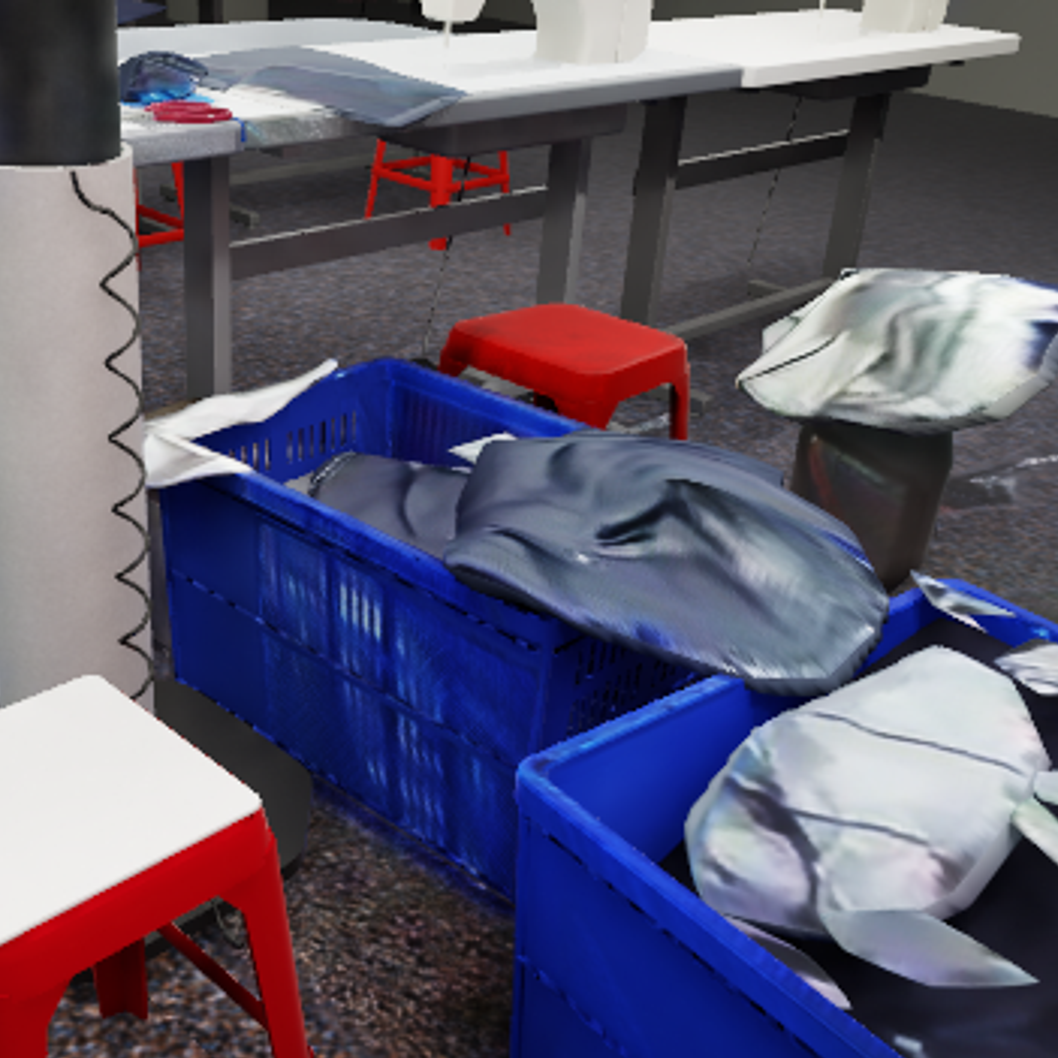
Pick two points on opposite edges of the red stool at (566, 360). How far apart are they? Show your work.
Physical size ≈ 38.1 cm
Opposite edges: (453, 325), (689, 398)
Size in the image = √((689 − 453)² + (398 − 325)²) = 247 px
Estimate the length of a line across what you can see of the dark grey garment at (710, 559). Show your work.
Physical size ≈ 48.3 cm
Opposite edges: (467, 479), (888, 619)
Size in the image = √((888 − 467)² + (619 − 479)²) = 444 px
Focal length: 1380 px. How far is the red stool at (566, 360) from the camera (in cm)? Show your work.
Distance from the camera = focal length × physical size ÷ size in the image = 1380 × 38.1 ÷ 247 = 212.9 cm
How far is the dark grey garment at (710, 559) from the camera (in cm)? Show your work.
Distance from the camera = focal length × physical size ÷ size in the image = 1380 × 48.3 ÷ 444 = 150.1 cm
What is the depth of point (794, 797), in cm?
126.7
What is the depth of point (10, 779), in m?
1.07
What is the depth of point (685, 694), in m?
1.33
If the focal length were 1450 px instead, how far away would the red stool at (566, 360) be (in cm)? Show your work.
Distance from the camera = focal length × physical size ÷ size in the image = 1450 × 38.1 ÷ 247 = 223.7 cm
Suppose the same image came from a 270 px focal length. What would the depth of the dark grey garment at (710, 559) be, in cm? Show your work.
Distance from the camera = focal length × physical size ÷ size in the image = 270 × 48.3 ÷ 444 = 29.4 cm
